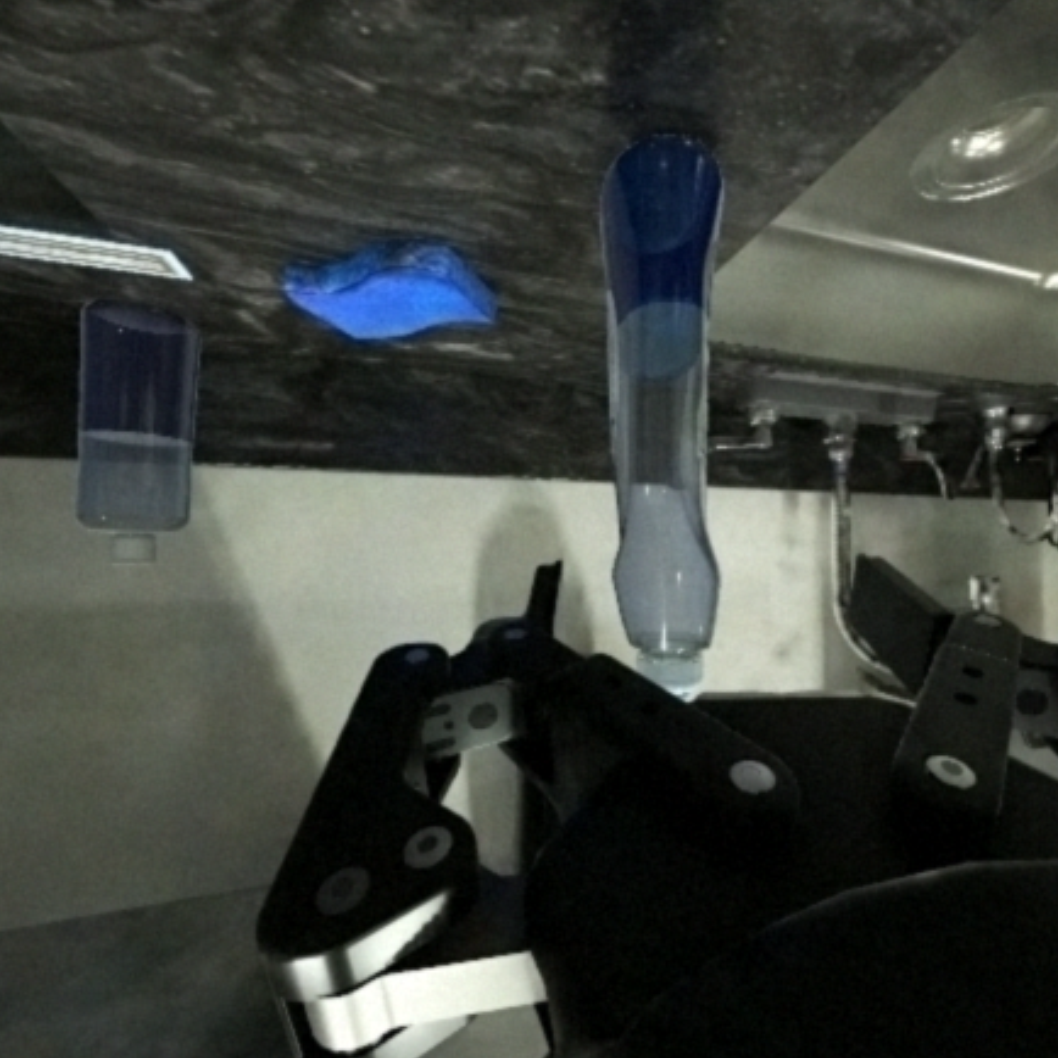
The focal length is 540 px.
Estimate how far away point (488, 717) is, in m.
0.109
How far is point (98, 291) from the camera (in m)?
0.361
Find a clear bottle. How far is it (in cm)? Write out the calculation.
Location: (649, 252)
Opposite edges: (661, 134), (661, 663)
Span in the image = 663 - 134 = 529 px
True span ≈ 21.8 cm
Depth = focal length · true span / span in the image = 540 · 21.8 / 529 = 22.3 cm
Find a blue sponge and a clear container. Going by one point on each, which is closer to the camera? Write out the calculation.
Blue sponge: at (366, 301), depth ≈ 32.9 cm
Clear container: at (132, 449), depth ≈ 37.2 cm
Compare the depths: 32.9 < 37.2
Closer to the camera: blue sponge
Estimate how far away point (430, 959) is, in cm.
6.2
